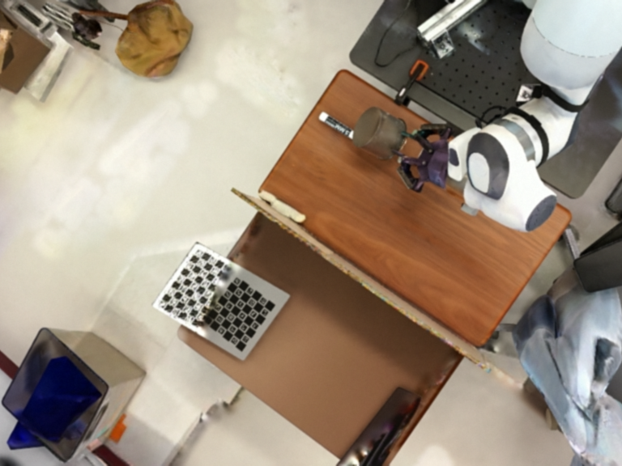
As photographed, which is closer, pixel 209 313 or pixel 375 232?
pixel 375 232

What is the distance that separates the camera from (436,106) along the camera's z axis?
1261 millimetres

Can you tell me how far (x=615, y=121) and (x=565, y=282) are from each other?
0.381m

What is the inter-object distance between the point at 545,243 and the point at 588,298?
144 mm

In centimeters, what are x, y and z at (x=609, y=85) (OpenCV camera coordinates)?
(64.2, -31.8, 121.0)

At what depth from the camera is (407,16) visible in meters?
1.282

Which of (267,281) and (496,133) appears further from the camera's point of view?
(267,281)

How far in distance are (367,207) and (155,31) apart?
124.2 centimetres

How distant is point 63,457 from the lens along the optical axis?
1.880 m

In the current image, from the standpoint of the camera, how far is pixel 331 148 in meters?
1.272

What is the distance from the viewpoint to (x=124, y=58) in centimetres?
208.8

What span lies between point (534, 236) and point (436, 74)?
414mm

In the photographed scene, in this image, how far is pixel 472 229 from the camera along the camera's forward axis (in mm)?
1218

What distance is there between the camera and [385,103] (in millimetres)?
1260

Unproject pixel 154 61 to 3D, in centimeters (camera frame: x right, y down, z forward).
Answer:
(-57.9, -63.7, 210.1)

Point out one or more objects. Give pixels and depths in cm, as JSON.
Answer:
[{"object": "silver metal pot", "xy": [373, 136], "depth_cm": 112.2}, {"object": "trash bin", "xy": [64, 399], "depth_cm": 189.3}, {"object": "dark rectangular slab", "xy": [375, 450], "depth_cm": 133.1}, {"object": "yellow-brown pouch", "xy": [151, 54], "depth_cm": 208.2}, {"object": "chequered board", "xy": [210, 289], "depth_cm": 138.4}]

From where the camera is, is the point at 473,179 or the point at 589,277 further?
the point at 589,277

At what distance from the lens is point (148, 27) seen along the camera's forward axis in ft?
6.692
